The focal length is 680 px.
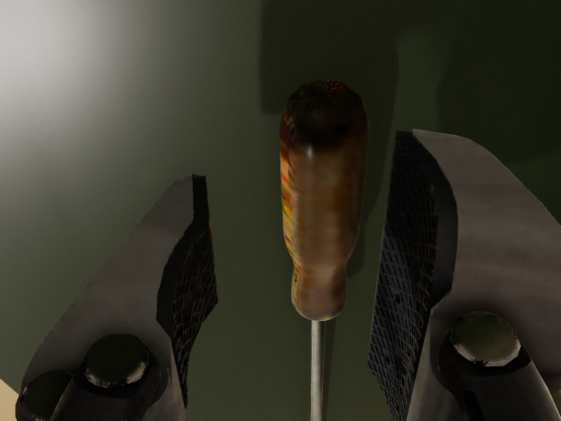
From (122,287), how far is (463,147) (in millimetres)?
55

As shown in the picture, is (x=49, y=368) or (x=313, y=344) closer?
(x=49, y=368)

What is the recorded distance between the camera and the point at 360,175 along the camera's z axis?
0.137 m

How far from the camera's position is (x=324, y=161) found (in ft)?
0.423

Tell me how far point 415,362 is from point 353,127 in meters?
0.047

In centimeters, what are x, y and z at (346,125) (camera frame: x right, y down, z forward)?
(1.2, -1.6, 12.5)

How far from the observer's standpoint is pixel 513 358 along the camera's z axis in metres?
0.077

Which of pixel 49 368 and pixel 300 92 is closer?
pixel 49 368

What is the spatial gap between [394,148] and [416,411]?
0.122ft

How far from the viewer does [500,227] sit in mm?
86

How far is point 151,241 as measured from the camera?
0.109 metres

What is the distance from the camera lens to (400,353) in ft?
0.389

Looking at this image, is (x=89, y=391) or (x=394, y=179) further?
(x=394, y=179)

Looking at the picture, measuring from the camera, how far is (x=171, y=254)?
0.352 feet

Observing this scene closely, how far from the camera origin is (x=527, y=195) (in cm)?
8.9

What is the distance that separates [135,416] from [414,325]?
1.80 inches

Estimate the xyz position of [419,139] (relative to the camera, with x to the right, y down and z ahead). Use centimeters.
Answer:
(2.0, -1.0, 9.7)

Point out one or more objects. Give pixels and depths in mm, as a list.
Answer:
- brown handled screwdriver [309, 117]: 125 mm
